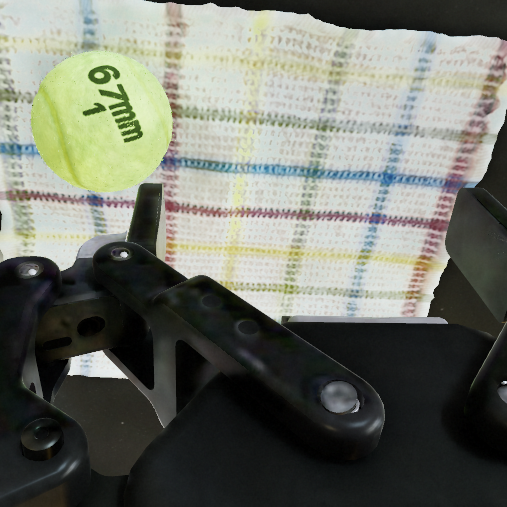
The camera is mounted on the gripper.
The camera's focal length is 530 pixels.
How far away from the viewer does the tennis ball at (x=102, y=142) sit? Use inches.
around 8.8 in
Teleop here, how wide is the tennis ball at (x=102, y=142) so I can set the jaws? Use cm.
around 6.3 cm
